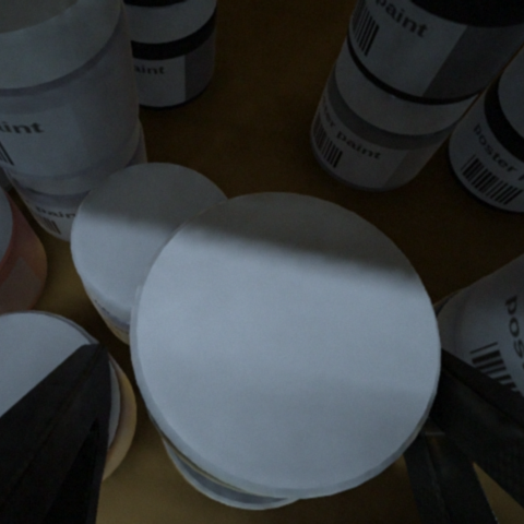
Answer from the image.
Query: Check the distance from my fingertips to the paint jar at (347, 155). (Unit: millimeters)
Result: ~112 millimeters
Query: In this wrist-cam shot, is the surface at (357, 105) right of the fingers? Write 1 for yes and 0 for no.
Result: 1
Query: Between the surface at (485, 166) and the surface at (487, 58), which lies closer to the gripper fingers?
Result: The surface at (487, 58)
Query: How far away along the pointing direction is the surface at (357, 105) from the gripper fingertips in millimeters?
Result: ~92 millimeters
